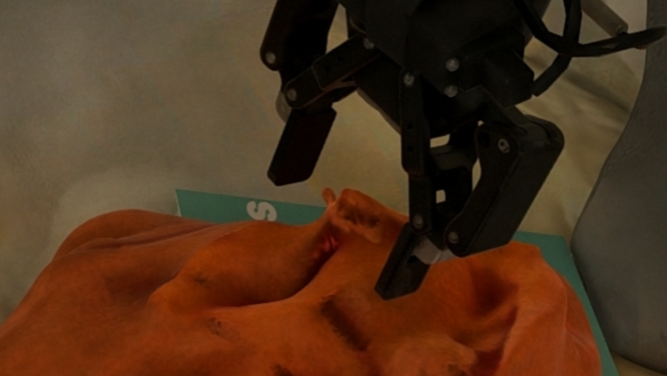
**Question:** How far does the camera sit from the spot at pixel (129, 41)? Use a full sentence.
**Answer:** The camera is separated from the spot at pixel (129, 41) by 1155 mm.

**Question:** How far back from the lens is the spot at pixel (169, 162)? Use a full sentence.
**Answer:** The spot at pixel (169, 162) is at a depth of 1119 mm.

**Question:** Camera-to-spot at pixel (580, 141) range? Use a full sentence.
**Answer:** In this image, the depth of the spot at pixel (580, 141) is roughly 1258 mm.

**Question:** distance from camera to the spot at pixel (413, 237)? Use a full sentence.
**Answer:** From where the picture was taken, the spot at pixel (413, 237) is about 768 mm away.

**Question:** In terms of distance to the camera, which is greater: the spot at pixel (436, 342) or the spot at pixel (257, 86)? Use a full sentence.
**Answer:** Between the spot at pixel (436, 342) and the spot at pixel (257, 86), the one lying at greater depth is the spot at pixel (257, 86).

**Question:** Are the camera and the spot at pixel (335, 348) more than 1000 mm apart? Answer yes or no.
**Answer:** no

